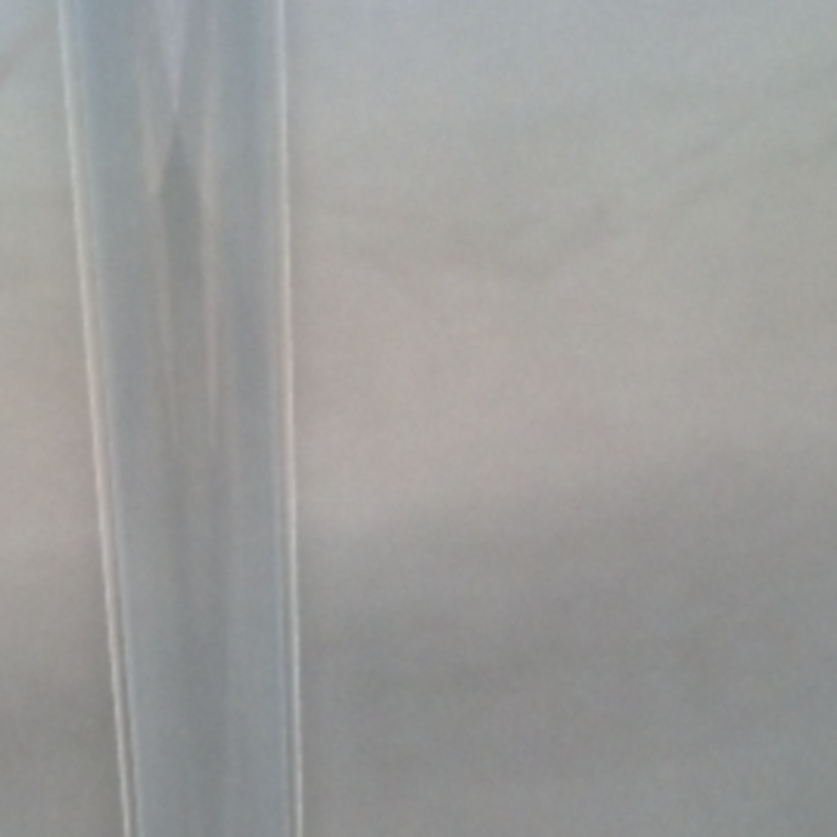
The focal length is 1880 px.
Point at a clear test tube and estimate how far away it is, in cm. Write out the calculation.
Position in the image: (175, 455)
Edge pixels: (99, 515), (295, 500)
Size in the image = √((295 − 99)² + (515 − 500)²) = 197 px
True size ≈ 1.3 cm
Depth = focal length × true size ÷ size in the image = 1880 × 1.3 ÷ 197 = 12.4 cm
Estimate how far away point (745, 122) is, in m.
0.124
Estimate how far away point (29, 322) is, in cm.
12.9
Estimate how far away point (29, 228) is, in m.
0.126
